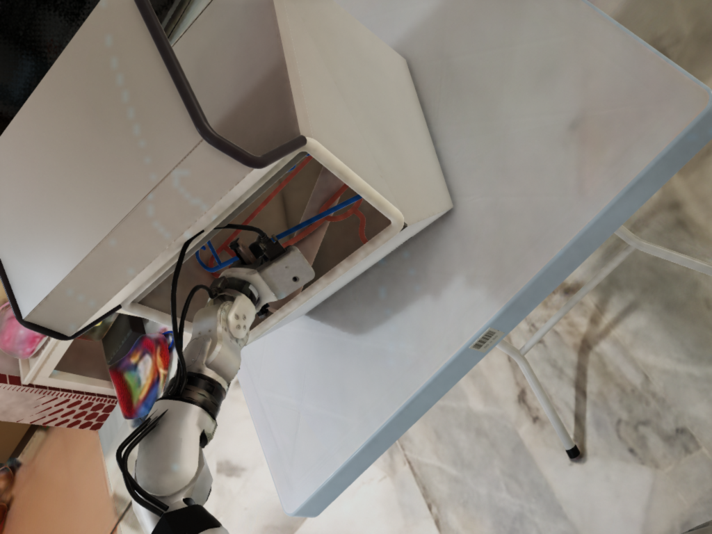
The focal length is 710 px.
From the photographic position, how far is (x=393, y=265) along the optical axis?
1009mm

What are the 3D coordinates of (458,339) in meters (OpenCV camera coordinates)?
(0.130, 0.092, 0.893)

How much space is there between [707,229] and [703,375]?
297mm

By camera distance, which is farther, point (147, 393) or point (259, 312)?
point (147, 393)

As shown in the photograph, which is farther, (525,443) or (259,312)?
(525,443)

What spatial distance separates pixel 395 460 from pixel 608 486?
584 millimetres

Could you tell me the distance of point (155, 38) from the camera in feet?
2.04

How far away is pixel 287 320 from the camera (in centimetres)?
103.9

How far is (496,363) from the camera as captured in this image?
5.627ft

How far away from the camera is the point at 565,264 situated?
33.15 inches

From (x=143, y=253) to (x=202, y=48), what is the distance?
0.34 meters

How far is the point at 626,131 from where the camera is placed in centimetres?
80.8

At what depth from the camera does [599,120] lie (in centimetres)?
83.7

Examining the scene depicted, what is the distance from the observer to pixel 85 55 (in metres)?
0.69

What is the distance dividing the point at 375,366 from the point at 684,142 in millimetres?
478

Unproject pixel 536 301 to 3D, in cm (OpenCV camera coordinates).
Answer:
(22.3, 4.3, 87.3)

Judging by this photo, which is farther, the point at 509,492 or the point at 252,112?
the point at 509,492

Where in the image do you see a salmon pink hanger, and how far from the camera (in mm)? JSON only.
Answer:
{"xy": [310, 228], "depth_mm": 1020}
